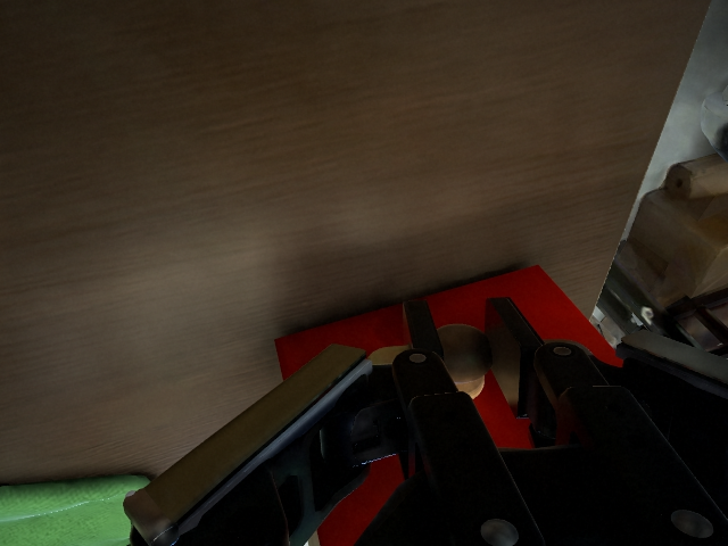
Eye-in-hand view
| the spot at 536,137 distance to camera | 18.0 cm |
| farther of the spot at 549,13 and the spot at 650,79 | The spot at 650,79 |
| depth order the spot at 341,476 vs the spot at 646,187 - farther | The spot at 646,187 |
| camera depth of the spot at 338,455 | 11.8 cm |
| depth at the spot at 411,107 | 15.8 cm |
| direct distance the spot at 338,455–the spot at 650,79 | 16.2 cm |
